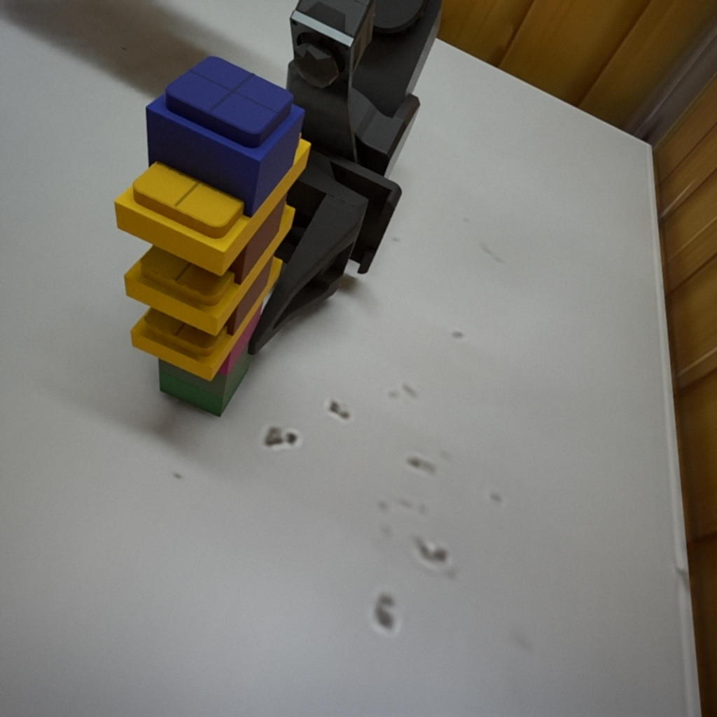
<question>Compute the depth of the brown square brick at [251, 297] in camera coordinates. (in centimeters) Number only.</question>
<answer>18.6</answer>
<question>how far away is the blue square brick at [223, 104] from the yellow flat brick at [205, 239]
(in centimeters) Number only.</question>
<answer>3.4</answer>
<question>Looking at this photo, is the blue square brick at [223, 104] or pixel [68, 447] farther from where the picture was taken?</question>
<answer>pixel [68, 447]</answer>
